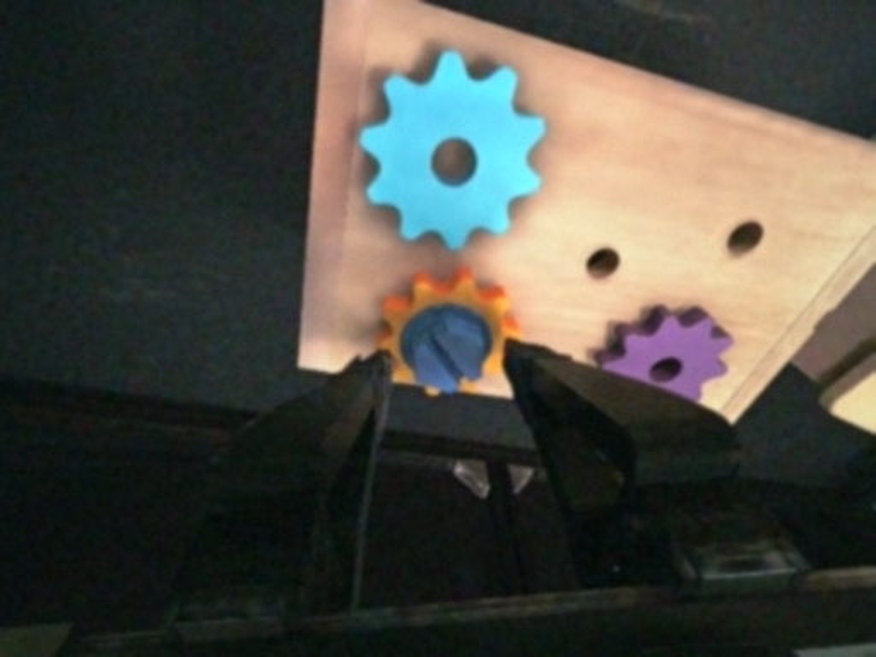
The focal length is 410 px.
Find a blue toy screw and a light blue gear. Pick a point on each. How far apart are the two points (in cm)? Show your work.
Blue toy screw: pixel (442, 363), depth ≈ 14.3 cm
Light blue gear: pixel (413, 118), depth ≈ 11.1 cm
Difference across the image ≈ 6.9 cm
Depth difference = 14.3 - 11.1 = 3.2 cm
Distance = √(difference across the image² + depth difference²) = √(6.9² + 3.2²) = 7.6 cm
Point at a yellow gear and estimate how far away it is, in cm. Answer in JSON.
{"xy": [473, 298], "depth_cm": 14.3}
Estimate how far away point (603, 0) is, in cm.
21.0
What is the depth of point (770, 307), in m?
0.164
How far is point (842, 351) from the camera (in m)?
0.236
